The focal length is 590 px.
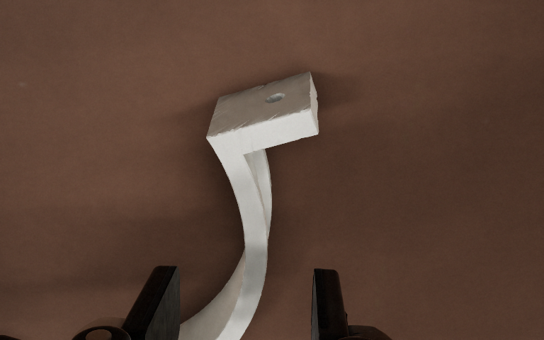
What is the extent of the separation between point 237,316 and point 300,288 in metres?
0.035

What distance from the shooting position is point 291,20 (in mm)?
164

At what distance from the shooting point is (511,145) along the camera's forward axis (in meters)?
0.180

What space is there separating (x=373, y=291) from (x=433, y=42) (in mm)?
92

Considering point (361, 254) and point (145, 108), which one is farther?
point (361, 254)

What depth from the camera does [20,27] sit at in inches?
6.64

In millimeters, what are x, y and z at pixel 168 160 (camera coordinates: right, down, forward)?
(-33, -3, 188)

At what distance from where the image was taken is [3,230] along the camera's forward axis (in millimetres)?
205

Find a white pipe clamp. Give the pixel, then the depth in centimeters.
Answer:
[276,107], 15.5 centimeters

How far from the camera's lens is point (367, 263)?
0.205 metres

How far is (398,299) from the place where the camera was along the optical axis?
21.2 centimetres

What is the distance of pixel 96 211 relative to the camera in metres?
0.199

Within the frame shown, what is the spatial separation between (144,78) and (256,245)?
59 millimetres

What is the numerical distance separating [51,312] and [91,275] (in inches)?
1.04

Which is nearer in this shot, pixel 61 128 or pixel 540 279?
pixel 61 128

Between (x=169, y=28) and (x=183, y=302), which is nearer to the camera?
(x=169, y=28)

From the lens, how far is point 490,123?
0.578 feet

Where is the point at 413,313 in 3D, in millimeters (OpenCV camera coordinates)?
(51, 52, 215)
